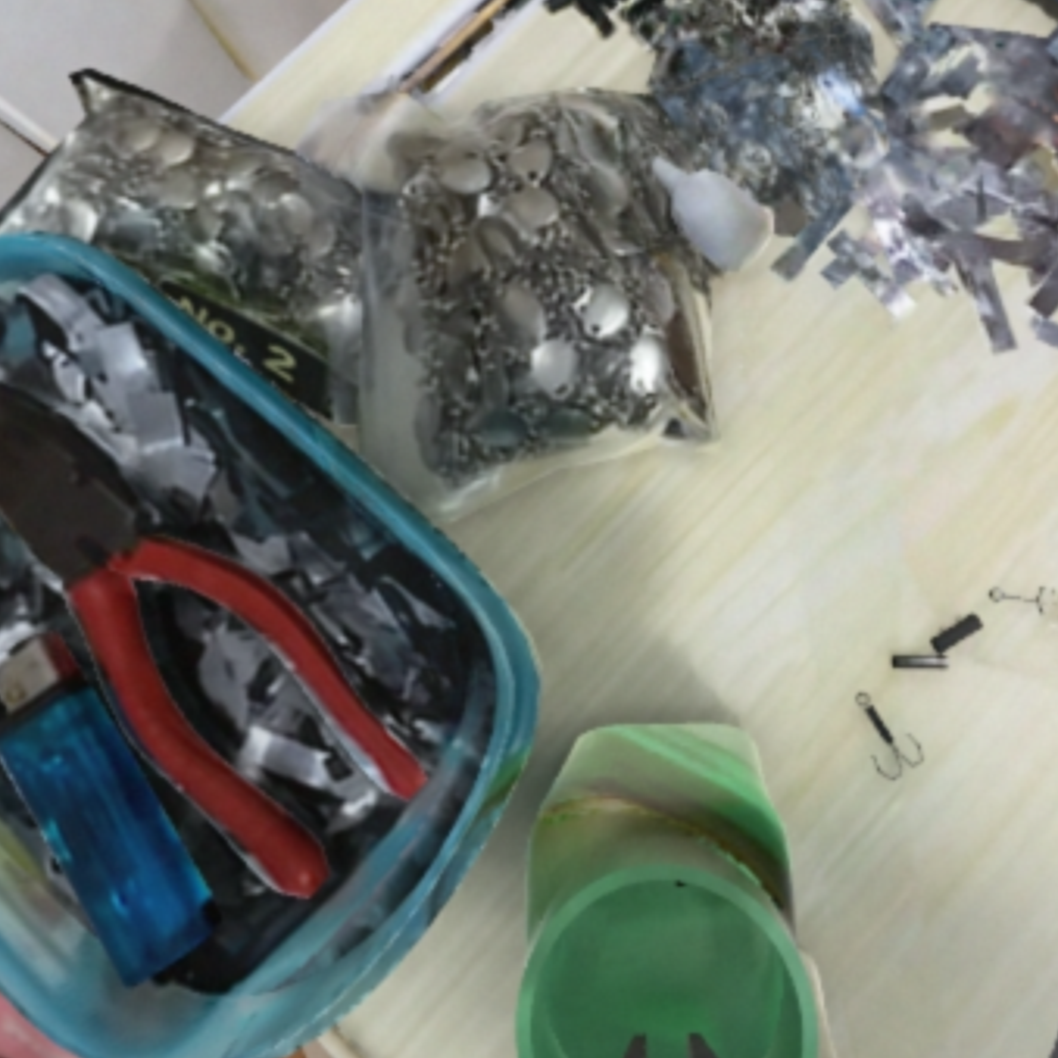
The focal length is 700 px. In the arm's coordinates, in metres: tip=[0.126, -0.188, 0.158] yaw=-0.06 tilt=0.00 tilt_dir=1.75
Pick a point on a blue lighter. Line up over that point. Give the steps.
Blue lighter: pixel (39, 734)
Where the gripper would land: (648, 816)
Offset right in the picture ≈ -0.146 m
Offset up in the picture ≈ 0.032 m
Picture right, in the arm's axes = (cos(yaw), sin(yaw)) = (cos(-0.06), sin(-0.06)) = (0.998, -0.060)
Picture up, in the arm's axes = (-sin(yaw), cos(yaw)) = (0.060, 0.998)
Move = offset right × picture right + offset up × picture up = -0.146 × (0.998, -0.060) + 0.032 × (0.060, 0.998) = (-0.144, 0.041) m
New position = tip + move = (0.126, -0.188) + (-0.144, 0.041) = (-0.018, -0.147) m
Length of the move = √((-0.144)² + 0.041²) = 0.150 m
Lined up before moving (within 0.02 m)? 0.150 ≥ 0.02, so no
